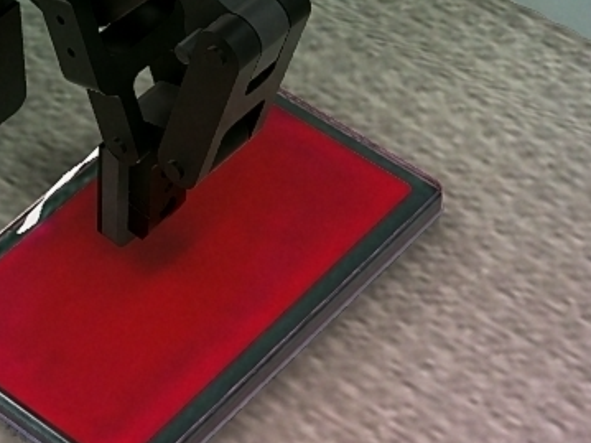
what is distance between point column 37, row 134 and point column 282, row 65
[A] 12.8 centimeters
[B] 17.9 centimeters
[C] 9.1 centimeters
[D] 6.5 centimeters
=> [A]
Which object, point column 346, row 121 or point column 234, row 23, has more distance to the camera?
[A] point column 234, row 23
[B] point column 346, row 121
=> [B]
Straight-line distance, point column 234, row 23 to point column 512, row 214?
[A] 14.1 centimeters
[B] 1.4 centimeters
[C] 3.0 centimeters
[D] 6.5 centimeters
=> [A]
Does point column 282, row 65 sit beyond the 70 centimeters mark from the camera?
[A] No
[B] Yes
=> [A]
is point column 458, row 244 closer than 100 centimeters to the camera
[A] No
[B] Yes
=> [B]
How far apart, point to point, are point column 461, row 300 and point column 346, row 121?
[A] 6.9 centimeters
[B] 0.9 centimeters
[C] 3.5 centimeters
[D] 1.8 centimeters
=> [A]
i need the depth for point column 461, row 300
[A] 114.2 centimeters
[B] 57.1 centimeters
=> [B]
